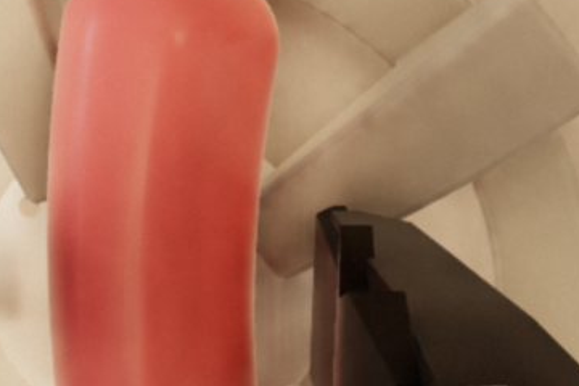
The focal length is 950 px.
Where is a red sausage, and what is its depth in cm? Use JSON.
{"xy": [148, 325], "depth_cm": 10.8}
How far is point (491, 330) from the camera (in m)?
0.09
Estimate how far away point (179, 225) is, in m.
0.11
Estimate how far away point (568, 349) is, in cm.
13.6
